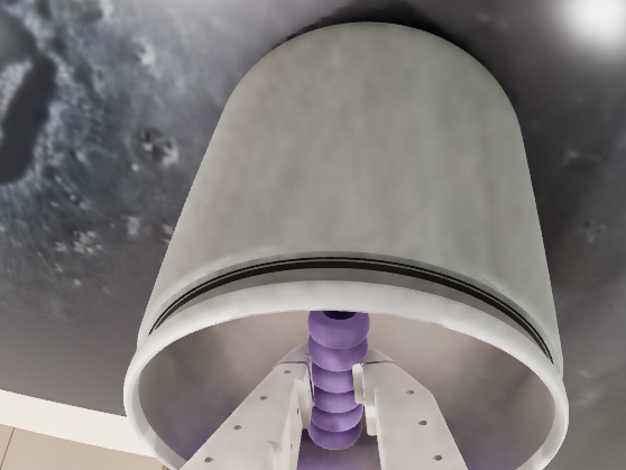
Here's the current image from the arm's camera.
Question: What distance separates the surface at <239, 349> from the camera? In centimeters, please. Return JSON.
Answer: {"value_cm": 15.6}

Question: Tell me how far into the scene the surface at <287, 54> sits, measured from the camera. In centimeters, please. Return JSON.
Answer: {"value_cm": 14.3}

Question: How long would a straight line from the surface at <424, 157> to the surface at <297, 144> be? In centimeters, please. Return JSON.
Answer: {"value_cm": 2.3}

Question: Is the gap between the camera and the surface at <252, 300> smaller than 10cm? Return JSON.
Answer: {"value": true}

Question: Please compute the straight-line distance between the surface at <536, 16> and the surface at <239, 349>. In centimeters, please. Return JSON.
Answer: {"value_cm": 12.0}

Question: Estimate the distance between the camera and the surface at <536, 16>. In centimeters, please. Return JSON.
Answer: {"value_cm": 14.1}

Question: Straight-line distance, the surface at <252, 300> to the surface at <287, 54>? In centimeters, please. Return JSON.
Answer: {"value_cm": 8.2}

